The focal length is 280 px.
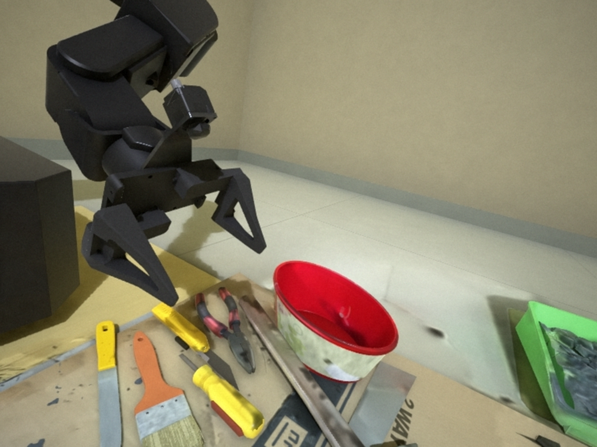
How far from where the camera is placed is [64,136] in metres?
0.256

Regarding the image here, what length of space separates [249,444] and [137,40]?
0.482m

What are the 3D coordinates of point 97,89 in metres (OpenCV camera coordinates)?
(-0.185, -0.123, 0.258)

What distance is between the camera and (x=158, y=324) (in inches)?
18.84

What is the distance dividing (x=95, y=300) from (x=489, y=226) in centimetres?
199.0

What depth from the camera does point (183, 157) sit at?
0.819 ft

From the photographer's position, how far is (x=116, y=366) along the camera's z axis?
39.0 cm

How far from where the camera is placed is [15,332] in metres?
0.426

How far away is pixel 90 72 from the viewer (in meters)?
0.255

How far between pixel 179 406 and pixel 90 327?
9.28 inches

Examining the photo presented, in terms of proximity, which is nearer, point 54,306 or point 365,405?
point 365,405

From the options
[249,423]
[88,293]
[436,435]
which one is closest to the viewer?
[249,423]

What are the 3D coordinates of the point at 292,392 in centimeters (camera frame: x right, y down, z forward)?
(-0.8, 24.2, 40.1)

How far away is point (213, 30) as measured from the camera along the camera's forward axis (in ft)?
1.454

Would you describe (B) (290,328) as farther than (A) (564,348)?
No

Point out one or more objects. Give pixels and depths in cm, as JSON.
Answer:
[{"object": "yellow handled long knife", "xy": [104, 355], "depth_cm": 39.2}, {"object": "yellow screwdriver", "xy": [228, 400], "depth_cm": 34.5}, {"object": "orange handled paint brush", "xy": [158, 424], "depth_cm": 32.0}, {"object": "flat gray strip", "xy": [376, 425], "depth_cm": 37.4}, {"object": "red plastic bucket", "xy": [325, 323], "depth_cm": 55.5}, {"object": "yellow utility knife", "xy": [161, 311], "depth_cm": 48.6}]

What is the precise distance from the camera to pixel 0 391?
1.125 feet

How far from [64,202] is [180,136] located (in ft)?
1.104
